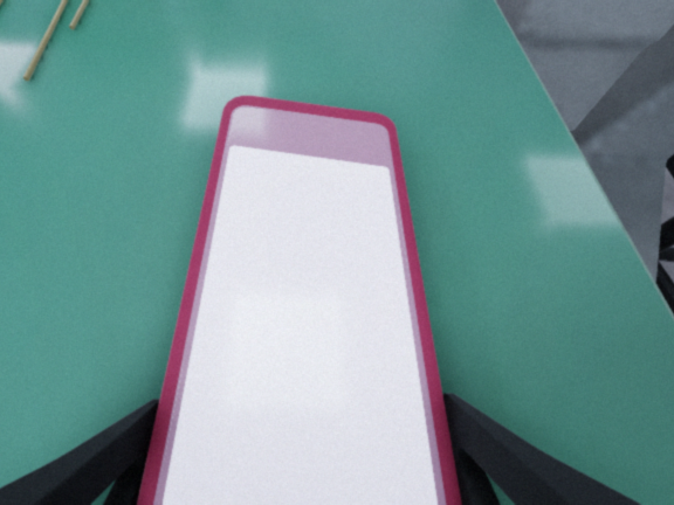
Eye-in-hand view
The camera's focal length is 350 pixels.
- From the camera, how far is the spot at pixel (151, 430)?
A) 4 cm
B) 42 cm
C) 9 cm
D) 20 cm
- C)
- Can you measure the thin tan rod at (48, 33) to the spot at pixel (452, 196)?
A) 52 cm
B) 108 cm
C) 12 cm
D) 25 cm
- D)
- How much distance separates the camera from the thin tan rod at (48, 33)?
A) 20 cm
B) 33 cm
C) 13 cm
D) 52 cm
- A)
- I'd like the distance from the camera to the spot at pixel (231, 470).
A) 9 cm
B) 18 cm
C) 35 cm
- A)
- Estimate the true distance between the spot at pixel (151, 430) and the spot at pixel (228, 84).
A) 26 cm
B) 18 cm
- B)
